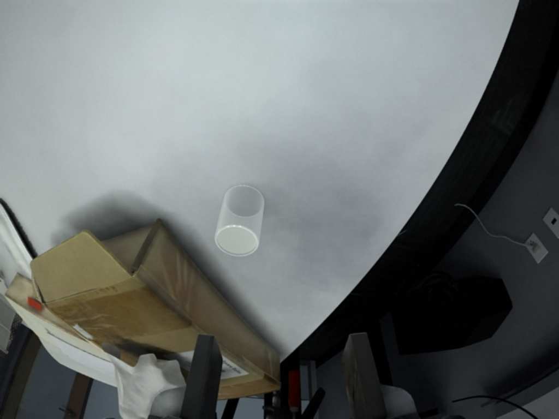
[request] What's the straight distance from the white paper sheet located at (107,369) over to the clear cylinder located at (234,209)? Measure in m. Reply in plain English.
[reply] The real-world distance between the white paper sheet located at (107,369) and the clear cylinder located at (234,209) is approximately 0.455m.
[request] What's the z-distance of the clear cylinder located at (234,209) from the camera? Measure in m. Reply in plain English.
[reply] The camera is separated from the clear cylinder located at (234,209) by 0.123m.
[request] What's the distance to the white paper sheet located at (107,369) from the camera position? Measure in m. Reply in plain English.
[reply] In this image, the depth of the white paper sheet located at (107,369) is roughly 0.321m.
[request] Tell me the distance from the viewpoint to pixel (235,407). Measure in m. Reply in plain English.
[reply] Along the camera's viewing axis, pixel (235,407) is 0.493m out.
[request] Guess how far pixel (292,15) is from the lens. Measure in m. Reply in plain English.
[reply] The distance from the camera to pixel (292,15) is 0.087m.
[request] From this vantage point, how far off is pixel (374,219)? Measure in m. Reply in plain English.
[reply] From the viewpoint of this photo, pixel (374,219) is 0.156m away.
[request] Please tell me the depth of pixel (434,396) as seen from the camera. Measure in m. Reply in plain English.
[reply] Looking through the camera, pixel (434,396) is about 0.840m away.
[request] From where the camera is, is pixel (292,20) the more distant one compared to pixel (311,414)? Write 1 for yes and 0 for no.
[reply] 0
